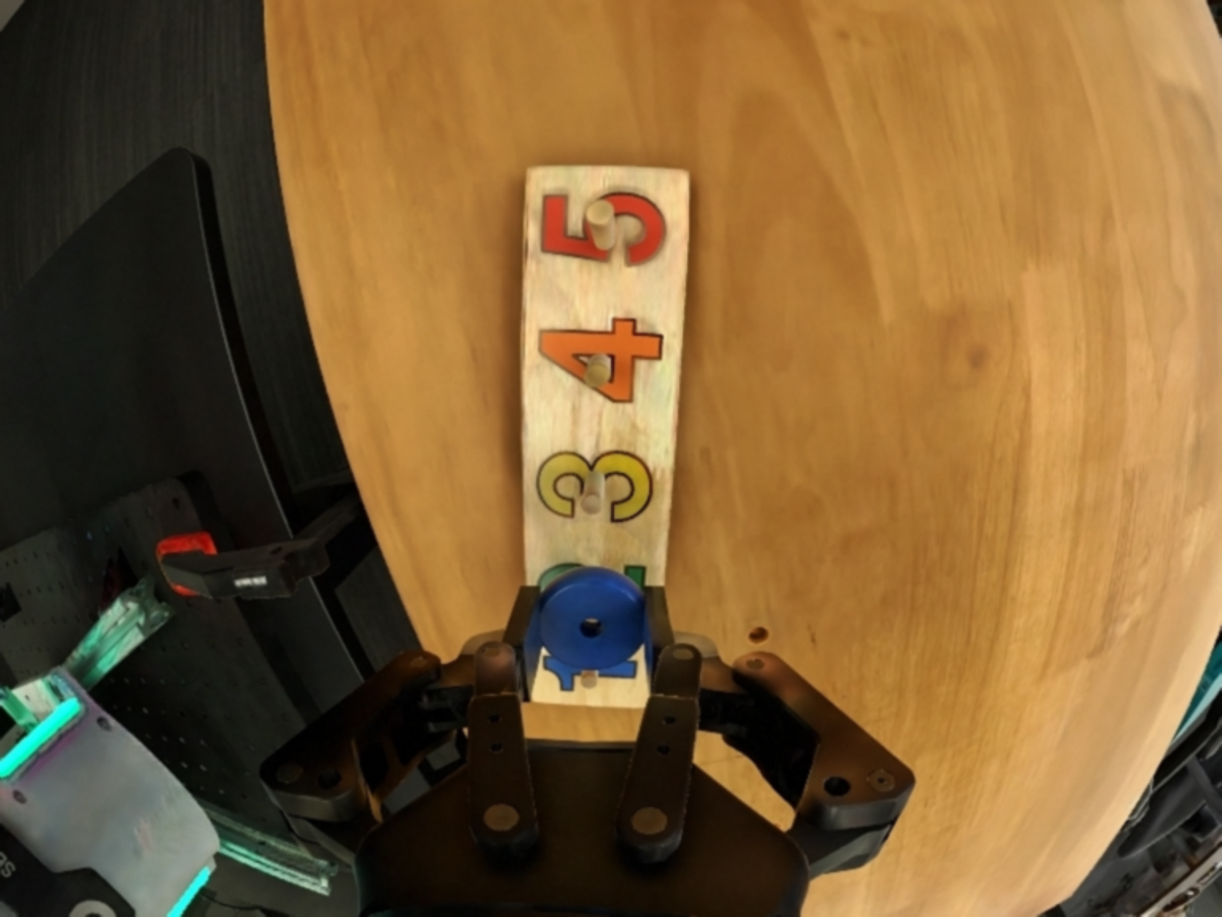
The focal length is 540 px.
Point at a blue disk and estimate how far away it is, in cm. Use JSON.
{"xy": [567, 643], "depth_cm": 17.1}
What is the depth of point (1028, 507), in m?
0.202
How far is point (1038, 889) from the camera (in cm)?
33.8
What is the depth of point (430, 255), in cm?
18.0
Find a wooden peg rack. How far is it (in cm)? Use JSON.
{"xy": [638, 218], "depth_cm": 16.4}
